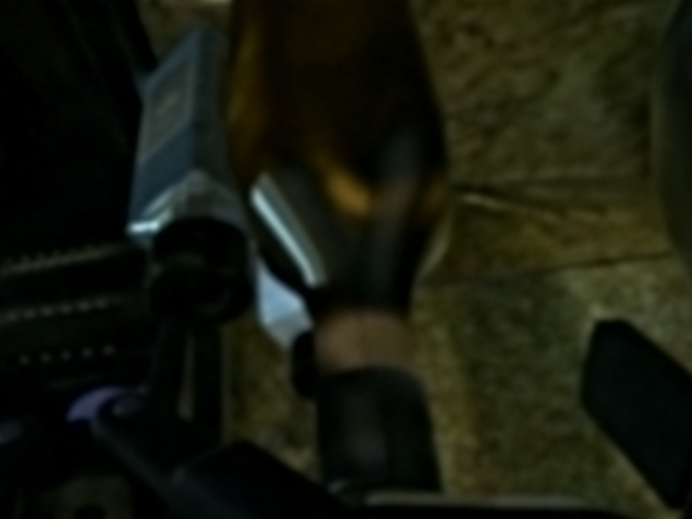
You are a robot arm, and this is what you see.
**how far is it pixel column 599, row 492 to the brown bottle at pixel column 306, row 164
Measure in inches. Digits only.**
15.0

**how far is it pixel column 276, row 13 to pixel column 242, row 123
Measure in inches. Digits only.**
2.3

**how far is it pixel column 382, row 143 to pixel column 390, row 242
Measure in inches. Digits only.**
1.2

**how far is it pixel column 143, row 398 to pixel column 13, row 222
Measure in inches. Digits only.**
16.9

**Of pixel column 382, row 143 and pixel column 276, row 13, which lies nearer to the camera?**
pixel column 382, row 143

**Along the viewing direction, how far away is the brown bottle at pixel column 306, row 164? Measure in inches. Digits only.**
8.6

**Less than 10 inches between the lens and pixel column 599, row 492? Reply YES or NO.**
NO

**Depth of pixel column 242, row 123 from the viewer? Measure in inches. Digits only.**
9.1

